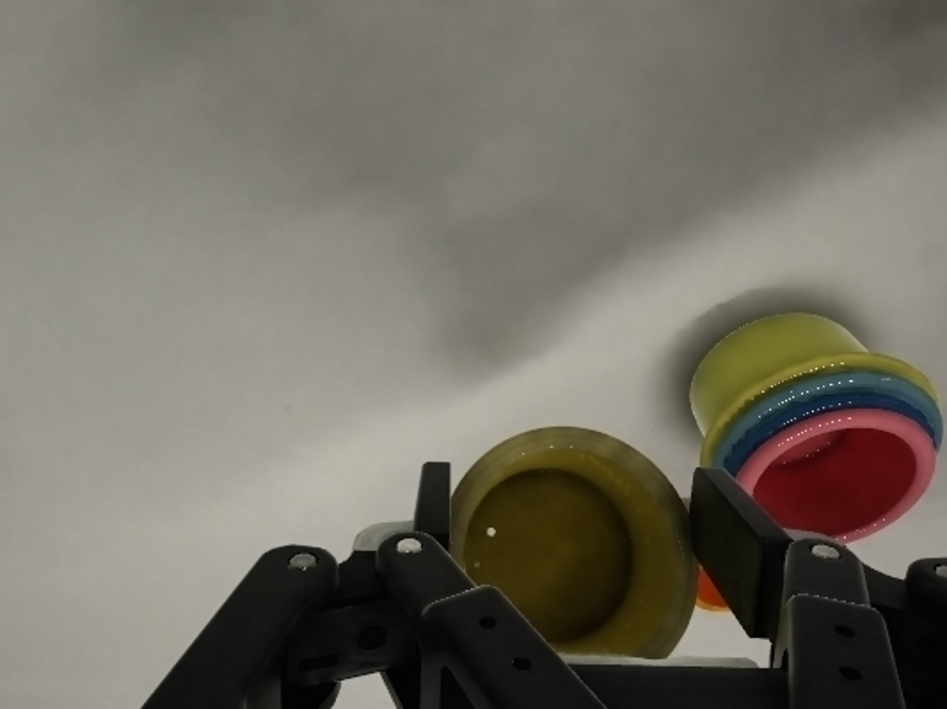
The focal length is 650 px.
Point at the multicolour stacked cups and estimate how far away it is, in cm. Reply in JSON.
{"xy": [791, 352], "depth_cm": 24.1}
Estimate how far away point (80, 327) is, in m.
0.272
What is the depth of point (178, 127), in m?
0.225
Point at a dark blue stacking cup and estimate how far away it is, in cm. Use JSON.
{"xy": [743, 450], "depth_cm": 23.1}
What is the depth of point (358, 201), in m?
0.240
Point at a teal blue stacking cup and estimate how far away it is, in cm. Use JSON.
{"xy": [917, 400], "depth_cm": 22.3}
